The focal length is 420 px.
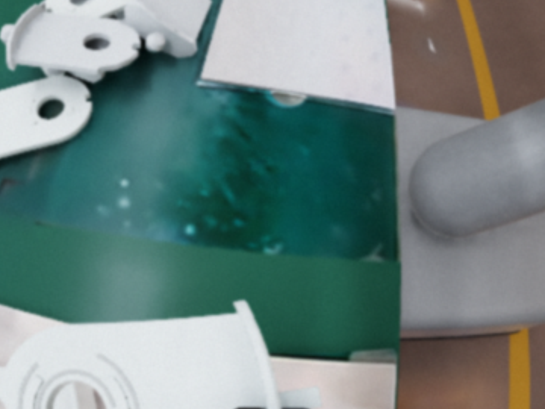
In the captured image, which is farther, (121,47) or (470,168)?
(470,168)

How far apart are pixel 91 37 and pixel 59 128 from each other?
63mm

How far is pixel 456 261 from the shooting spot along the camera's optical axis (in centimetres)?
73.7

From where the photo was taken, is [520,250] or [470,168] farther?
[520,250]

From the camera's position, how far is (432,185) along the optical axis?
644 mm

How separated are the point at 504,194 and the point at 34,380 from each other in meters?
0.628

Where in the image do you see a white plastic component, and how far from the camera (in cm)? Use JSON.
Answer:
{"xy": [38, 43], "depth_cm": 22.7}

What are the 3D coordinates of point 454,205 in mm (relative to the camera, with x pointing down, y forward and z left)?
(5, 623, -285)

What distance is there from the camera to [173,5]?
0.904ft

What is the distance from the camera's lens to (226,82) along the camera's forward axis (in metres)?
0.276

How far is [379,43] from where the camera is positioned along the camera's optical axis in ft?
1.002

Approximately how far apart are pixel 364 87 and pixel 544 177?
0.408m

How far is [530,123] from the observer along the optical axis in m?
0.538

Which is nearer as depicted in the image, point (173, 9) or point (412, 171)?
point (173, 9)

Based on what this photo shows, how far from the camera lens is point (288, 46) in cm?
29.3

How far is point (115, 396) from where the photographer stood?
0.340 feet

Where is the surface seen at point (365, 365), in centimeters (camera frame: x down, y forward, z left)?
(8.7, 21.4, -4.9)

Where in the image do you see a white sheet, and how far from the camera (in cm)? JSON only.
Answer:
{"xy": [276, 2], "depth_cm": 31.2}

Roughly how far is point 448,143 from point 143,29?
54.4 centimetres
